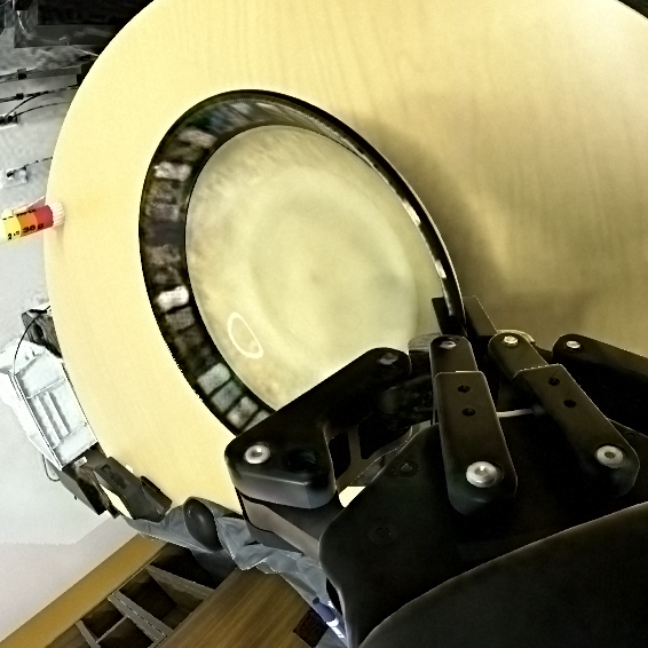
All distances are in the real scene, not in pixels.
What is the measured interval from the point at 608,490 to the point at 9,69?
2.027 metres

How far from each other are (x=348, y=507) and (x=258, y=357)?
0.673 ft

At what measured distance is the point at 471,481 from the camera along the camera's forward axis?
0.223 ft

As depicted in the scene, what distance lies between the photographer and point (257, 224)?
24.5 cm

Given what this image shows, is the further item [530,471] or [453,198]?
[453,198]

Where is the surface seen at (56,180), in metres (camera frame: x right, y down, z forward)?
(-0.345, -0.172, 0.467)

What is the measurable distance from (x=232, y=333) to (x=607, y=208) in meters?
0.225

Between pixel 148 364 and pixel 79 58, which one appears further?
pixel 79 58

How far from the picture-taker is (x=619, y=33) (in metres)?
0.127

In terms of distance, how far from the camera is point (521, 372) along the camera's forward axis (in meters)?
0.098

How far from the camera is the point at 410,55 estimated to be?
0.613ft

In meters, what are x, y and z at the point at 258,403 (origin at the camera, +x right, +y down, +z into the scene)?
(-0.041, 0.050, 0.269)

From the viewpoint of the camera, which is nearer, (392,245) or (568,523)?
(568,523)

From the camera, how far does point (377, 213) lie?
0.635 feet

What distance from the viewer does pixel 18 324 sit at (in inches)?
56.74

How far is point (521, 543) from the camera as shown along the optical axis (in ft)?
0.199

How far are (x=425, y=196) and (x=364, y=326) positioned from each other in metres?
0.075
